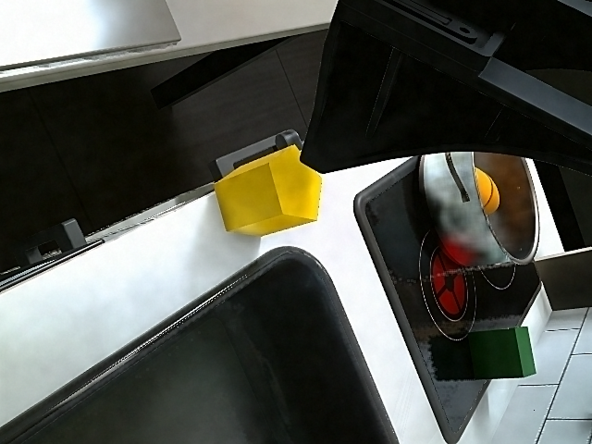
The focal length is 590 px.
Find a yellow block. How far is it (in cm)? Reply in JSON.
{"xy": [288, 191], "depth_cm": 28.4}
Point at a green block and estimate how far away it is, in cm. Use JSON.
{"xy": [498, 353], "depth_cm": 45.5}
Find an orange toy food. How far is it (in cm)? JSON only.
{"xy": [489, 209], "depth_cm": 48.5}
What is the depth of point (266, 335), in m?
0.372
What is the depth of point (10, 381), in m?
0.209
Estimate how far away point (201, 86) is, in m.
0.940
